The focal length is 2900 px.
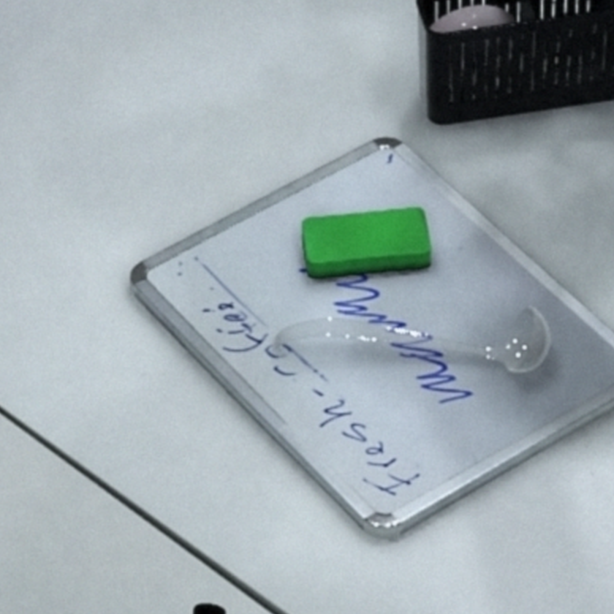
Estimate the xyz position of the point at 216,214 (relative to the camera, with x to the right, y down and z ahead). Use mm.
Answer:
(-78, -80, 2500)

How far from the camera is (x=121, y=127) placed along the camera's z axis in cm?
258.0

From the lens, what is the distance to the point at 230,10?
8.815ft

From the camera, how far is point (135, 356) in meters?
2.387

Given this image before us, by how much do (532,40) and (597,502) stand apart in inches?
17.95

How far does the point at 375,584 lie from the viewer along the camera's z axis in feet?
7.266

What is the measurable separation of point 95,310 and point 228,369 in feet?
0.462

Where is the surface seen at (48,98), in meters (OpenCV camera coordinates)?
(-0.233, -0.187, 2.609)

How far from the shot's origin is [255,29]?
105.00 inches

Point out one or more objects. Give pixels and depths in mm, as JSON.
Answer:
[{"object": "green eraser", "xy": [325, 252], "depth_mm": 2413}, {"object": "long black container", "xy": [608, 45], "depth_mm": 2532}, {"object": "clear spoon", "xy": [518, 355], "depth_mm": 2350}]

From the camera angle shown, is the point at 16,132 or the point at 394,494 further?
the point at 16,132

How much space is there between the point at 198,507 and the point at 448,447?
0.203 m

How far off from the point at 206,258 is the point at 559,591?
0.446 metres

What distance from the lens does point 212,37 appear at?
2661 millimetres

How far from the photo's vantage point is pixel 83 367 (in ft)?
7.807

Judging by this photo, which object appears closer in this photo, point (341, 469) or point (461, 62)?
point (341, 469)

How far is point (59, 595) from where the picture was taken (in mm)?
2220

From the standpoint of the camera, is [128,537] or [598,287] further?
[598,287]
